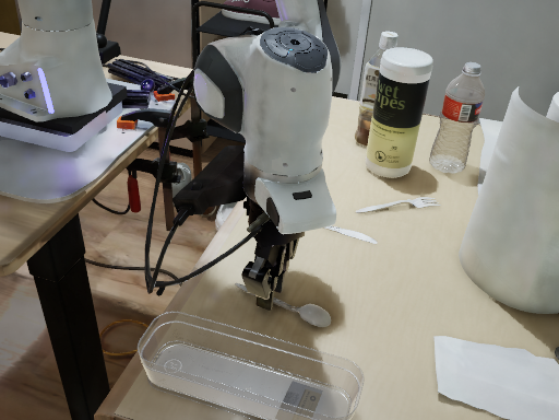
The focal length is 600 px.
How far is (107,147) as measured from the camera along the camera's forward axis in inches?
39.72

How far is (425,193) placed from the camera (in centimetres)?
104.8

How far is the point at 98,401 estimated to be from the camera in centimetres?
127.1

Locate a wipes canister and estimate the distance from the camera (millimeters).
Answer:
(394, 146), 1036 millimeters

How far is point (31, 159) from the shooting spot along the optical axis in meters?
0.965

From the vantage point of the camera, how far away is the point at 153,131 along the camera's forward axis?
1.076m

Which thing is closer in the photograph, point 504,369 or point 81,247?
point 504,369

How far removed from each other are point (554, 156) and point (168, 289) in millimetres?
1409

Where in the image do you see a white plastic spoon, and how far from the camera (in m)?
[312,313], 0.781 m

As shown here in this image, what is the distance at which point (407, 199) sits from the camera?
101.0 cm

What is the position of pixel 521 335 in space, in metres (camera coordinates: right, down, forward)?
(0.319, 0.165, 0.789)

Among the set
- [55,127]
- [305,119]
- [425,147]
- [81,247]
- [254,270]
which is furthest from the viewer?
[425,147]

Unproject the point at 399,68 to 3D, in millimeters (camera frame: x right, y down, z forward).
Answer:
(192, -227, 958)

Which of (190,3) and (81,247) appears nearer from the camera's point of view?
(81,247)

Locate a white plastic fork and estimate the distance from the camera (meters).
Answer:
(416,202), 1.018 meters

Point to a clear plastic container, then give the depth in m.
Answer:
(236, 364), 0.716 m

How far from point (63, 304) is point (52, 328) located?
81 millimetres

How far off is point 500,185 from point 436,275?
0.172 meters

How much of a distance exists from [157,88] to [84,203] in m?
0.365

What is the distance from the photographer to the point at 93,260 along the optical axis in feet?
6.501

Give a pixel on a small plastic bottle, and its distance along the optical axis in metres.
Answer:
(454, 120), 1.036 metres

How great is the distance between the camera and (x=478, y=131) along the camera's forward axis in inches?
49.04
